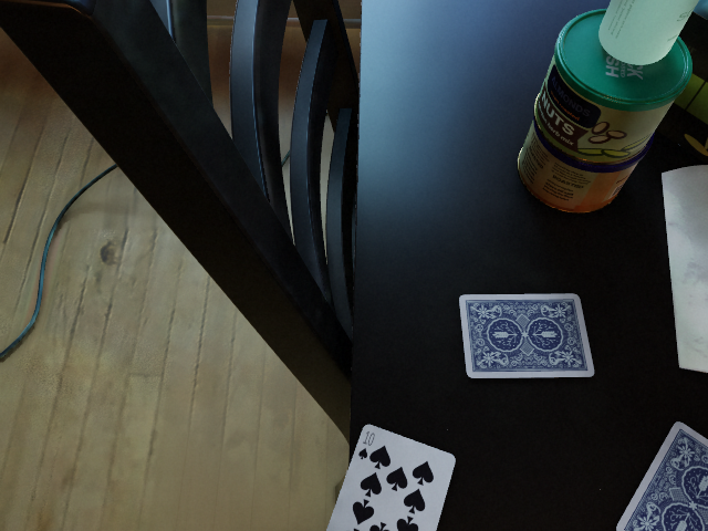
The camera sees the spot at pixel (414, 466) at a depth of 40.3 cm.
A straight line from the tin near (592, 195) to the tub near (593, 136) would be 6.7 cm long.
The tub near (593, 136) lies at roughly 41.8 cm from the camera.
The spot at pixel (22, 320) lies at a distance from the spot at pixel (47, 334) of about 6.4 cm.
